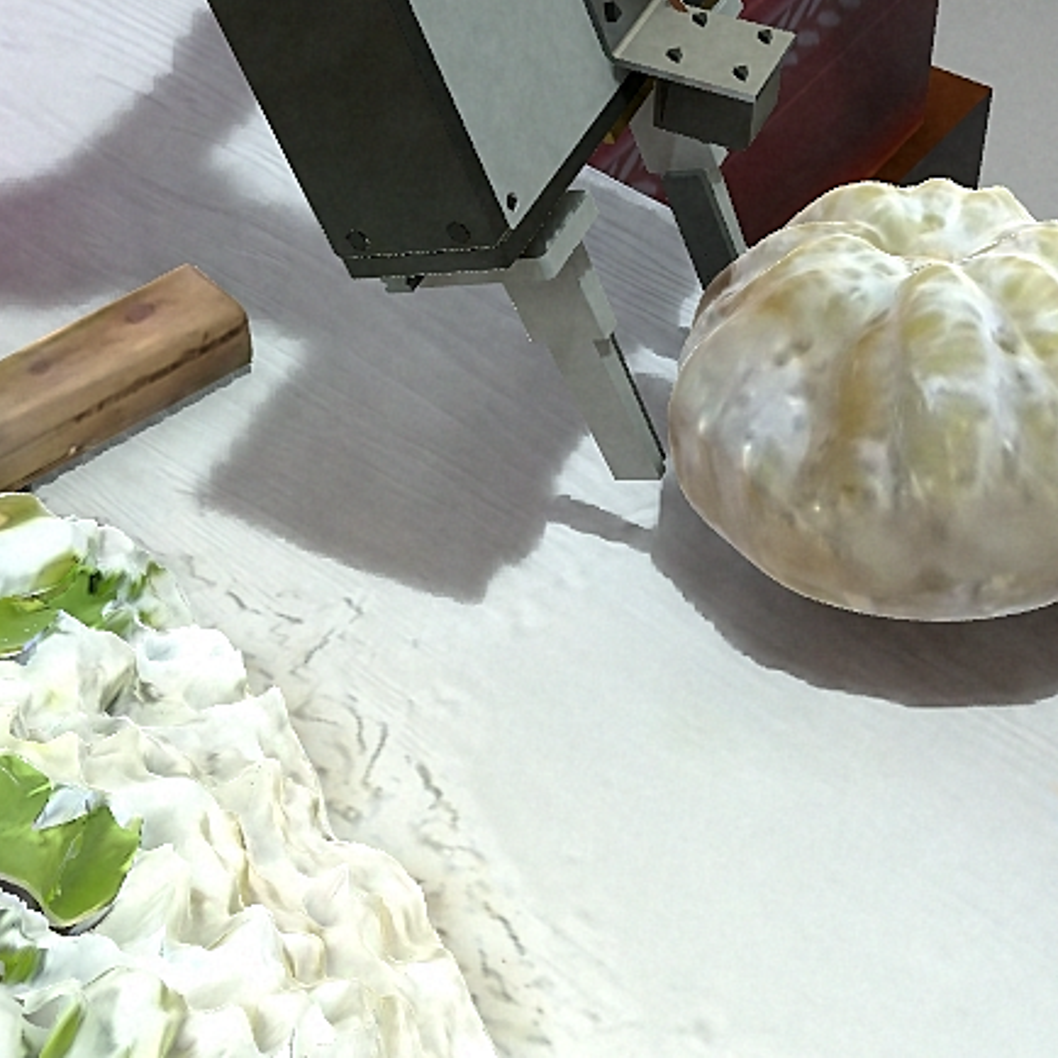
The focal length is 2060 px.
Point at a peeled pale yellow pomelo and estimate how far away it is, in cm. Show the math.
Position in the image: (854, 359)
Endpoints: (825, 601), (1031, 217)
Size in the image = √((1031 - 825)² + (601 - 217)²) = 436 px
Physical size ≈ 10.4 cm
Depth = focal length · physical size / size in the image = 2060 · 10.4 / 436 = 49.1 cm
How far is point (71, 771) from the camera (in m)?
0.435
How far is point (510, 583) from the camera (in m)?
0.528
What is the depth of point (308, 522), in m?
0.544
